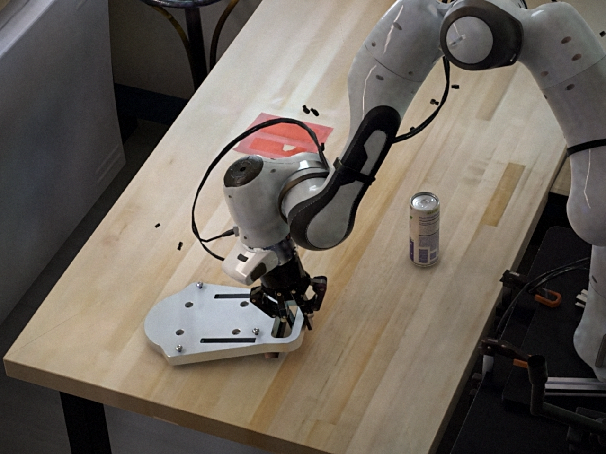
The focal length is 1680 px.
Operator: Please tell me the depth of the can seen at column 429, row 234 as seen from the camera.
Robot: Close to 2.93 metres.
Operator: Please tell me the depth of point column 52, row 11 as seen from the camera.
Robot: Close to 3.82 metres.
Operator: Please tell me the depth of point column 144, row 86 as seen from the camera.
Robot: Close to 4.48 metres.
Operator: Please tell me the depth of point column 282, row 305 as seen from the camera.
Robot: Close to 2.78 metres.
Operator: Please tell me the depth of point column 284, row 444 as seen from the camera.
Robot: Close to 2.70 metres.
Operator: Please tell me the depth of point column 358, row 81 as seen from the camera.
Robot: Close to 2.52 metres.
